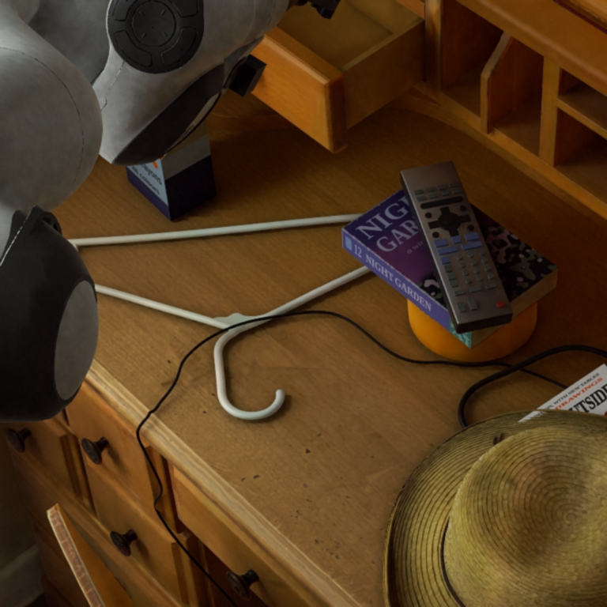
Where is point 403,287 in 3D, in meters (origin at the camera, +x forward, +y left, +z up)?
(1.636, -0.088, 0.014)

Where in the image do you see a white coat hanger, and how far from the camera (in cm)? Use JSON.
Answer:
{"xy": [355, 274], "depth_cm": 172.0}

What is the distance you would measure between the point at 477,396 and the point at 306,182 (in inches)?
12.24

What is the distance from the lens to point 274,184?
5.959 feet

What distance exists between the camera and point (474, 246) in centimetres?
161.9

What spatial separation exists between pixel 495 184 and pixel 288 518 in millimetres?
430

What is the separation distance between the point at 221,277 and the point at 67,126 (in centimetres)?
63.3

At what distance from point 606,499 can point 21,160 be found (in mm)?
561

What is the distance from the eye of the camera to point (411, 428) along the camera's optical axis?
1.610m

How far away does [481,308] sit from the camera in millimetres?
1575

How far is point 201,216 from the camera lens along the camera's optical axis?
5.886 feet

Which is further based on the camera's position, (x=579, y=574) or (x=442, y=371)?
(x=442, y=371)

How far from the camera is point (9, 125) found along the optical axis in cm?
105.7

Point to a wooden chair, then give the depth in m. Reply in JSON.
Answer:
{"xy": [107, 589], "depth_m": 1.550}

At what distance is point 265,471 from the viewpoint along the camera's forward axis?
158.9cm

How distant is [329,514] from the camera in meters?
1.556

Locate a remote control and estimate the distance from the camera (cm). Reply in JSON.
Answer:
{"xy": [474, 308], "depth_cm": 157.3}

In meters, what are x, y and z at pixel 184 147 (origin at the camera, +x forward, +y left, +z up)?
(1.738, 0.111, 0.145)

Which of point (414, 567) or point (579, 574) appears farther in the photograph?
point (414, 567)
